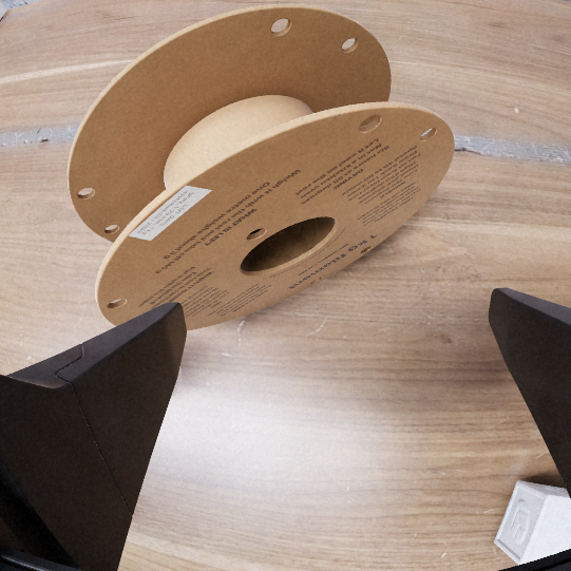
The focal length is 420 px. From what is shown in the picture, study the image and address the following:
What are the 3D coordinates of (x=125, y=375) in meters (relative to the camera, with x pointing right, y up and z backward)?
(-0.033, -0.019, -0.079)

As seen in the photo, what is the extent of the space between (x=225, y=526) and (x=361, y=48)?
0.324 metres

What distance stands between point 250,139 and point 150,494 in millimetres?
282

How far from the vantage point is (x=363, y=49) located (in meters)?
0.183

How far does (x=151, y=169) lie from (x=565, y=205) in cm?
32.9

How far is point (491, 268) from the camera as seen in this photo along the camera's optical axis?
29.7cm

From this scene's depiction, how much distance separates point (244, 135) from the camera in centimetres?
17.8

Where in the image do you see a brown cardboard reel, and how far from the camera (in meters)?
(243,189), 0.139 meters

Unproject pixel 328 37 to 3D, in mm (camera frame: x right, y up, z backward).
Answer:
(19, 114, -167)

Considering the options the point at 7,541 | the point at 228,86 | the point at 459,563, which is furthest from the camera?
the point at 459,563

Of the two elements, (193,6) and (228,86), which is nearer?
(228,86)

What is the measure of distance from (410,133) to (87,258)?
293mm

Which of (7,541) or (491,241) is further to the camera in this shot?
(491,241)

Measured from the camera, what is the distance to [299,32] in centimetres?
15.7

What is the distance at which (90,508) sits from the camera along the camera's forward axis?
0.064 m

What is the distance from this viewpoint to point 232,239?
0.563 feet

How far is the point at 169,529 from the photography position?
0.278m

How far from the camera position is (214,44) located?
146 millimetres
